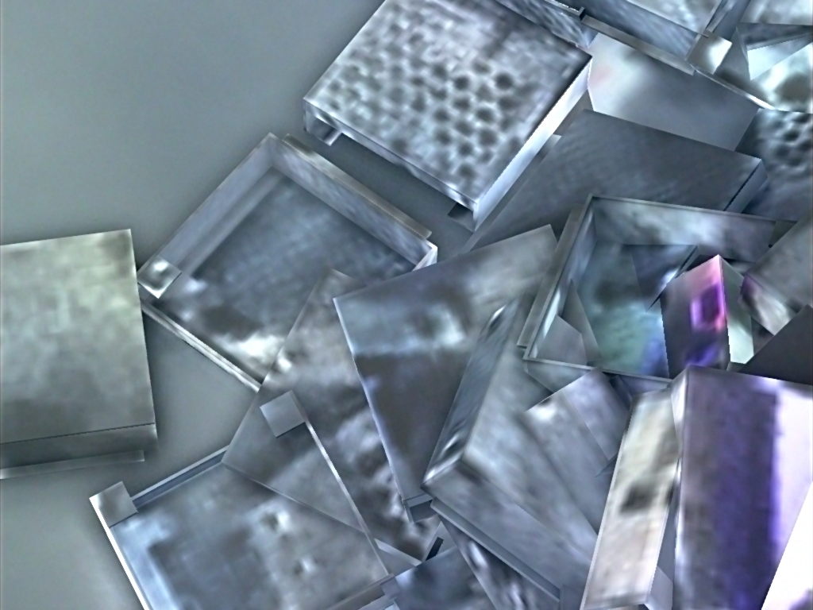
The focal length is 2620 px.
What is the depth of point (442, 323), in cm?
47.2
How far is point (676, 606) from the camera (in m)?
0.40
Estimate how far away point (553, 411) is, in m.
0.44
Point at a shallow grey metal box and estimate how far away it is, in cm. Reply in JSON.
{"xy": [453, 91], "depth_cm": 52.5}
